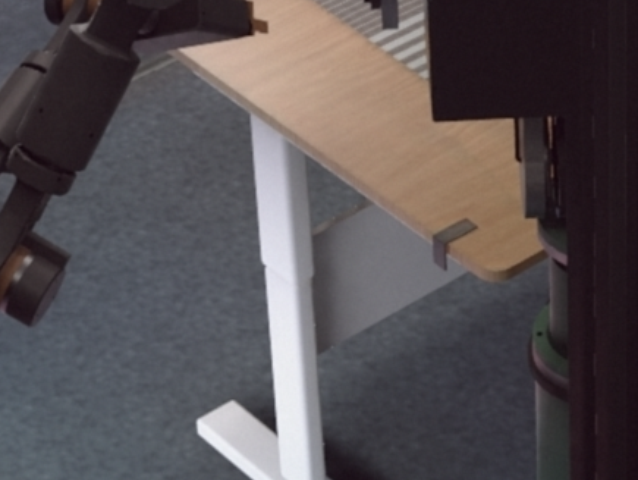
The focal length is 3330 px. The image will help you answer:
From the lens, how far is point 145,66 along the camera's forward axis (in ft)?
15.779

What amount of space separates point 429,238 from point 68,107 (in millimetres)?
562

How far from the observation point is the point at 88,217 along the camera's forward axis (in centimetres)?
453.9

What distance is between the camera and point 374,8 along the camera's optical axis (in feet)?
9.775

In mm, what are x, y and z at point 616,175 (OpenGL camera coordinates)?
(177, 38, -1987)

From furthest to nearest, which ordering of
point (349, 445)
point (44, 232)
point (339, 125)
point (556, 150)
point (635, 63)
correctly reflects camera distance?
point (44, 232) → point (349, 445) → point (339, 125) → point (556, 150) → point (635, 63)

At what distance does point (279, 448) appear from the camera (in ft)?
13.491

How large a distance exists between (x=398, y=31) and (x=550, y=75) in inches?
32.23

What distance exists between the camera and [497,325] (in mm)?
4315

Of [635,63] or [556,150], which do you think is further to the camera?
[556,150]

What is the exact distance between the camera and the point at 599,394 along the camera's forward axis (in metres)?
2.099

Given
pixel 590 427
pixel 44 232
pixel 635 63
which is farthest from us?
pixel 44 232

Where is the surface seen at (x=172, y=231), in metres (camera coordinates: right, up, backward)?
(-0.198, 0.012, -4.506)

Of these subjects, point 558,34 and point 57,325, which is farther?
point 57,325

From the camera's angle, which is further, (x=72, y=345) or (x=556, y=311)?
(x=72, y=345)

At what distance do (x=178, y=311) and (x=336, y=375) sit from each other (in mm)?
250

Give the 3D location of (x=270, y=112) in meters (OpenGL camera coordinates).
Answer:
(-0.053, 0.140, -3.659)

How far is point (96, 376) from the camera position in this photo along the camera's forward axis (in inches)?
168.45

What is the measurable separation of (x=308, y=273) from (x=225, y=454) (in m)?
0.395

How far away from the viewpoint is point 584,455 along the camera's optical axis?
2.150 meters

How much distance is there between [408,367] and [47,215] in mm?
598

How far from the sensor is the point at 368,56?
3732 mm

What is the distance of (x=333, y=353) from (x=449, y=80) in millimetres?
1365
